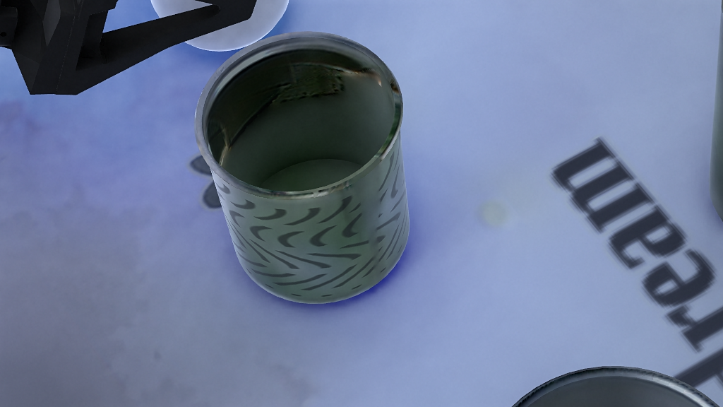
Comparing pixel column 31, row 80 with pixel column 575, row 401, the object at greater depth is pixel column 31, row 80.
The distance from the camera to the green cup at pixel column 311, row 217 is 629 mm.
Looking through the camera, pixel column 294, row 239 is about 641 mm away.
Relative to the camera, pixel column 264, row 234 sits at a depth of 644 mm.
